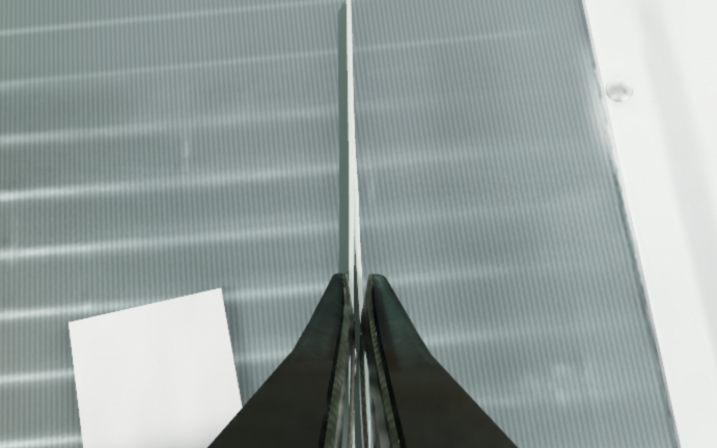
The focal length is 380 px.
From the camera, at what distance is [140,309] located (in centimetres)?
13.0

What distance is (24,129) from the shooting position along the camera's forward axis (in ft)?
0.472

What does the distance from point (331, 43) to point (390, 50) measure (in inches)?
0.92

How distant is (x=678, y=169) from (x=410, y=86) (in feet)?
0.335

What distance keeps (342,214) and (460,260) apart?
56mm

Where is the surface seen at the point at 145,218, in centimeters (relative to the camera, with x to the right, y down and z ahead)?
(-7.9, -0.2, 13.9)

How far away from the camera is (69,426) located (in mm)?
127

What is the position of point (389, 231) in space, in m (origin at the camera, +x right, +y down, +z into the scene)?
(0.011, 0.003, 0.139)

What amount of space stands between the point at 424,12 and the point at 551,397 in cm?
15.0

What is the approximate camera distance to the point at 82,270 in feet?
0.444

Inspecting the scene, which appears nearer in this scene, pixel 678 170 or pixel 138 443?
pixel 138 443

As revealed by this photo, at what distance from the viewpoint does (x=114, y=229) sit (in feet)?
0.452

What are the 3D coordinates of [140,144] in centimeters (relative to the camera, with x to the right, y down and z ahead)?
(-8.3, -3.0, 14.3)

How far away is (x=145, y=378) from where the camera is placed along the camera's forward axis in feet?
0.414

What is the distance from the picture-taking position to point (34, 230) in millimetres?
137

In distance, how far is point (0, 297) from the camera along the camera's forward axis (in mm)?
133

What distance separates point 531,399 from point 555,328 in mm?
26

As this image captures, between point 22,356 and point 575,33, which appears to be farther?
point 575,33

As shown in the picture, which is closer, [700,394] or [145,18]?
[700,394]

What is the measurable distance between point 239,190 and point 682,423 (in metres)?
0.172

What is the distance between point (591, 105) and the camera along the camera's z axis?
148 mm
